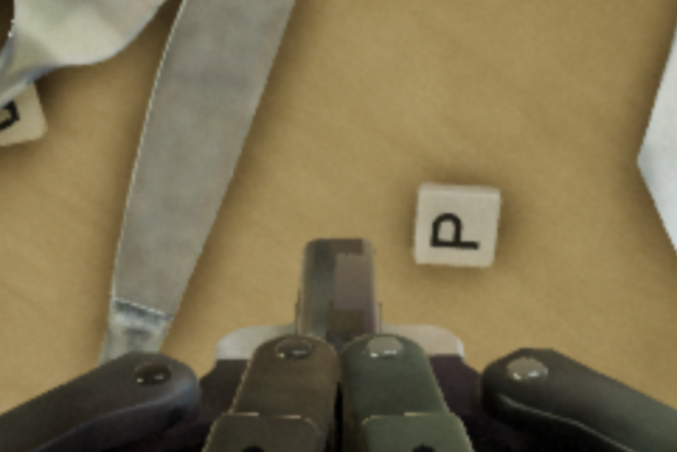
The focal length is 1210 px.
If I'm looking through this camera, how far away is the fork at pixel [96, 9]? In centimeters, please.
26.0 centimeters.
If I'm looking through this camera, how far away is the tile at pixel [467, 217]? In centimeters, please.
27.7 centimeters.
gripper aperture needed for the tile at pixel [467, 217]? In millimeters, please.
19 millimeters.
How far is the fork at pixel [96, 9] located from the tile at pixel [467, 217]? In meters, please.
0.094 meters.
